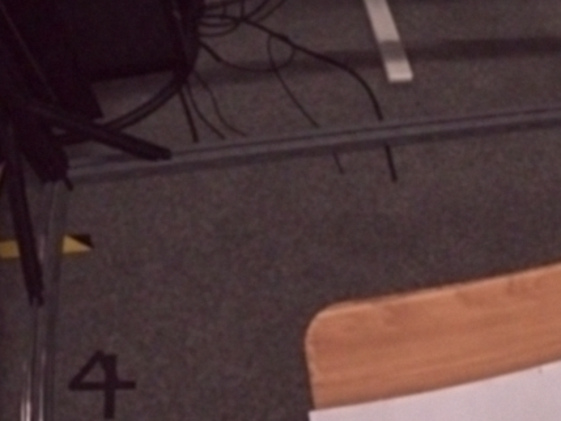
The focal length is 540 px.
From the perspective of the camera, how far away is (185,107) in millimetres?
1515

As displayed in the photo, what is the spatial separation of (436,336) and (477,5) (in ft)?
5.171

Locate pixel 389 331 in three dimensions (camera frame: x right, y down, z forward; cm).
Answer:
(9.6, 11.0, 47.3)

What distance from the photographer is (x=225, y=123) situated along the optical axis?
4.865 ft

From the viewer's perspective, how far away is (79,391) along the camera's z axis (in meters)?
1.130

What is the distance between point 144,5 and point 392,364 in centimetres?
119.3

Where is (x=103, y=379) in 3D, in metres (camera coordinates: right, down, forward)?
(-0.399, 0.382, 1.142)

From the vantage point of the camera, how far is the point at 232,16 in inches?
67.46

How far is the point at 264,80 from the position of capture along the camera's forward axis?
1567 mm

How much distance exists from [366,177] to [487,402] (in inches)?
38.79

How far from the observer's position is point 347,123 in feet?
4.792

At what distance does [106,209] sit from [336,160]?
0.615 m

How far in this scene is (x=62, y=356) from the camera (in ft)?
3.854

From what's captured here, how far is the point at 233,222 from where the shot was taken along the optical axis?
1.327 meters

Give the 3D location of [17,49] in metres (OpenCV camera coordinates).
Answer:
(-0.606, -0.350, 1.100)

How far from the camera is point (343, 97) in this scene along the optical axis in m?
1.511
